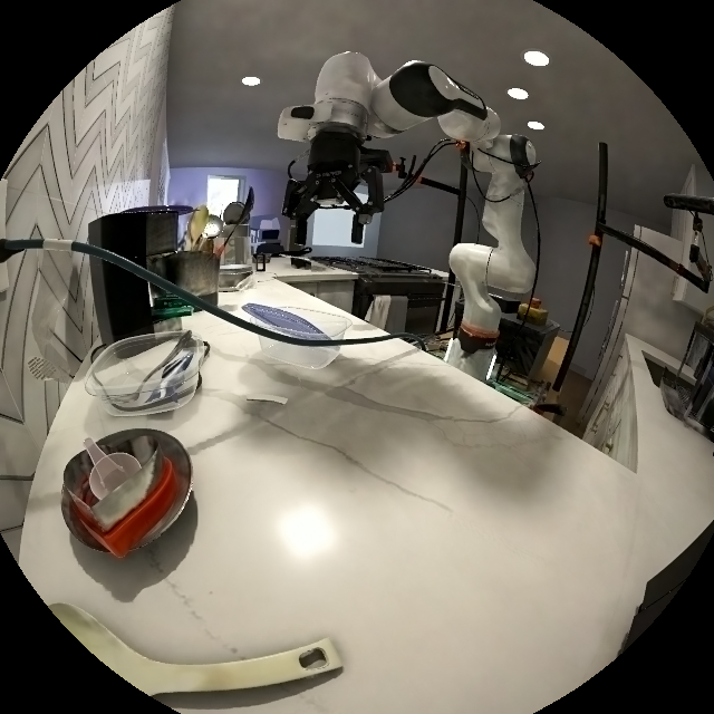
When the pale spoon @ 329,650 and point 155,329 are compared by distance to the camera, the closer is the pale spoon @ 329,650.
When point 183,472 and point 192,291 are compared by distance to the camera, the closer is point 183,472.
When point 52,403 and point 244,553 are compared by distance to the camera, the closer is point 244,553.
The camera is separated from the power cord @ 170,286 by 20.4 cm.
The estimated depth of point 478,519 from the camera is 19.3 cm.
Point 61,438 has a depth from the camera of 17.8 cm.
